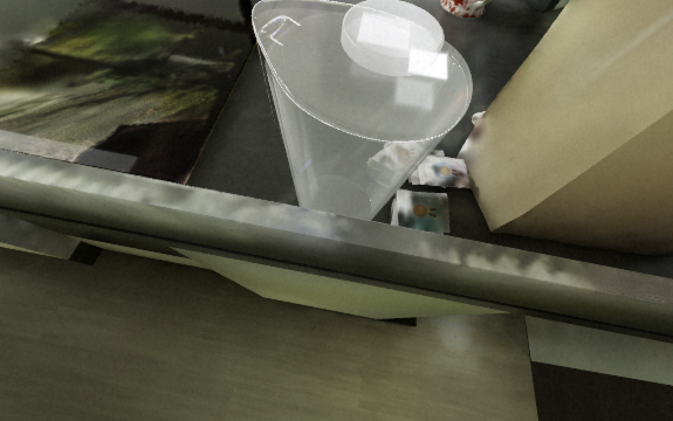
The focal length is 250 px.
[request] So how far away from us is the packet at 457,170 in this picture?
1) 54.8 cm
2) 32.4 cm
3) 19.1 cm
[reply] 2)
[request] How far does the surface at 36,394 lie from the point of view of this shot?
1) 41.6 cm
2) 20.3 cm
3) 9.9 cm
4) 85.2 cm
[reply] 4)
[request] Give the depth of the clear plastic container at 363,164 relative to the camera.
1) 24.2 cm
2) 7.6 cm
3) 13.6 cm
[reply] 3)
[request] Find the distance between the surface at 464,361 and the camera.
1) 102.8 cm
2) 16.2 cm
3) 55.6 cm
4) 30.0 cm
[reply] 1)
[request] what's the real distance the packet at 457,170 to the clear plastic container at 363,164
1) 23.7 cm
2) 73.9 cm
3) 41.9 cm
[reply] 1)
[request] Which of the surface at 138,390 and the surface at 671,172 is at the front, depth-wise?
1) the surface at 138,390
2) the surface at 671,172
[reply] 2)
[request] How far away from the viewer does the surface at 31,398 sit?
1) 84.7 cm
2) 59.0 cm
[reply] 1)
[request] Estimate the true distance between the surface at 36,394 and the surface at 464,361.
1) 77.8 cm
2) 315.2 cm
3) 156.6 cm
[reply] 3)
